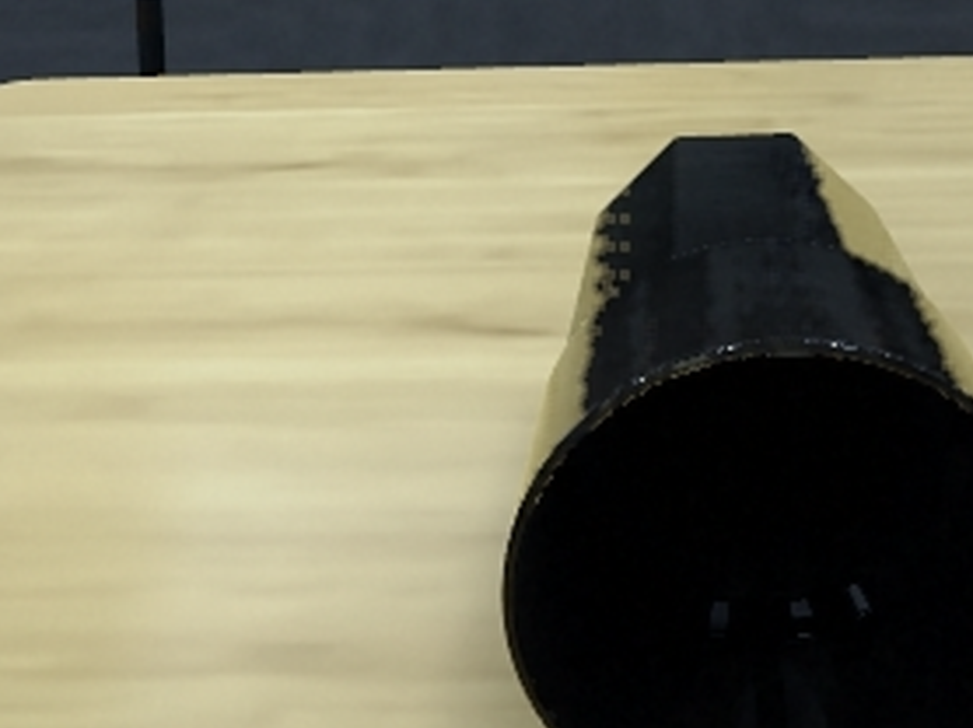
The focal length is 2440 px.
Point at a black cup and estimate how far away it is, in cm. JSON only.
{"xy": [838, 610], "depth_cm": 38.6}
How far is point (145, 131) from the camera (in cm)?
58.0
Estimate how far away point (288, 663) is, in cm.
39.4
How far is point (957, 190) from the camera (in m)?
0.526
